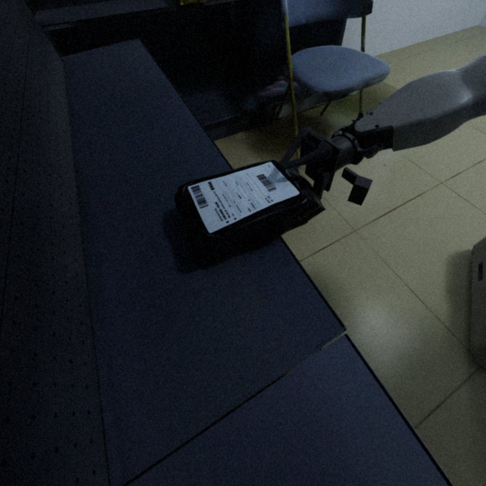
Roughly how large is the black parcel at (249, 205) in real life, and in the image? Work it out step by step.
Physical span ≈ 22.3 cm
Endpoints: (184, 229), (309, 183)
Span in the image = √((309 − 184)² + (229 − 183)²) = 133 px
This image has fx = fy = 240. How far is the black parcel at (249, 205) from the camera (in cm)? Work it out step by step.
Distance from the camera = focal length × physical span ÷ span in the image = 240 × 22.3 ÷ 133 = 40.2 cm
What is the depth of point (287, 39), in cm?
105.6
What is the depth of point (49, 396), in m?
0.219
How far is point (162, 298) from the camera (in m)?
0.343
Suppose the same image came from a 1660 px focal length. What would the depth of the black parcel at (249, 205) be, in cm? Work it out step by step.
Distance from the camera = focal length × physical span ÷ span in the image = 1660 × 22.3 ÷ 133 = 278.3 cm
